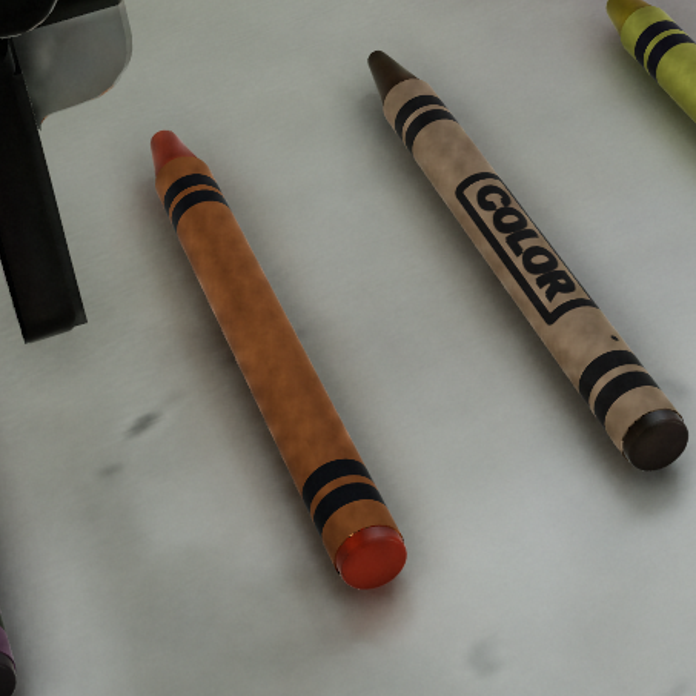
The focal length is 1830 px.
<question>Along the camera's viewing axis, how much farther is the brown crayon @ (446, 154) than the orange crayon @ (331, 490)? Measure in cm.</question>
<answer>Approx. 4.6 cm.</answer>
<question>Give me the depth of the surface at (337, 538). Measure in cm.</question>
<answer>Approx. 19.2 cm.</answer>
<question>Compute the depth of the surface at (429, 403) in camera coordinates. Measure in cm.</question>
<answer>Approx. 21.6 cm.</answer>
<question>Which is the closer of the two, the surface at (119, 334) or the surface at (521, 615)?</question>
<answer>The surface at (521, 615).</answer>
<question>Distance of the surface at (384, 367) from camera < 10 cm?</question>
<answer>No.</answer>
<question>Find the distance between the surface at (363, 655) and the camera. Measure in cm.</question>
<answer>Approx. 18.8 cm.</answer>
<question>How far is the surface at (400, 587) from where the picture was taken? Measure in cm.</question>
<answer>Approx. 19.5 cm.</answer>
